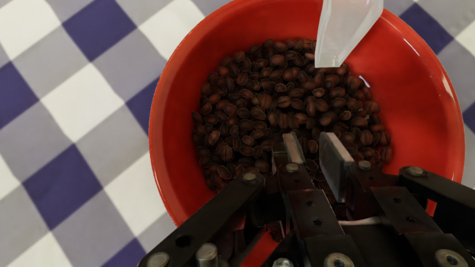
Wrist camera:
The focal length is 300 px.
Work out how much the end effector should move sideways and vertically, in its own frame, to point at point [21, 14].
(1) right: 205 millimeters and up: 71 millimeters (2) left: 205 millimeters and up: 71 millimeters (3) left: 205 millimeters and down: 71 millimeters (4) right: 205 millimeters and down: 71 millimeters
(2) left: 205 millimeters and up: 71 millimeters
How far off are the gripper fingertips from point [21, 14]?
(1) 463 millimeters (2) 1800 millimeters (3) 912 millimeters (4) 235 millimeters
(4) 235 millimeters
